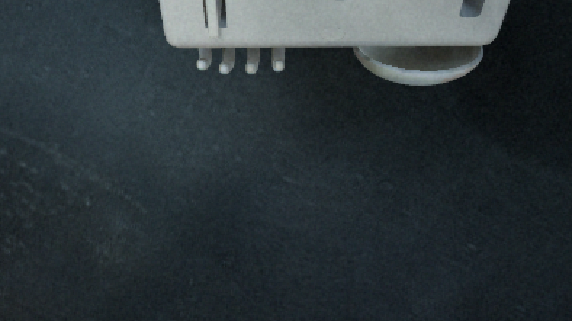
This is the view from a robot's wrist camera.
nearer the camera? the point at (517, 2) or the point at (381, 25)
the point at (381, 25)
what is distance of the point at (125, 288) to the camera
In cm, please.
about 22.0 cm
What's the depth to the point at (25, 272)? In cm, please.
about 21.7 cm
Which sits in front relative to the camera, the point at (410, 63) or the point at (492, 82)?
the point at (410, 63)
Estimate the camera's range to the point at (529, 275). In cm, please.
about 22.8 cm
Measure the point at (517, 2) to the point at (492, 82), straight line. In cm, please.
about 3.2 cm
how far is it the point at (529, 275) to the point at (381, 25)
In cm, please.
about 17.6 cm
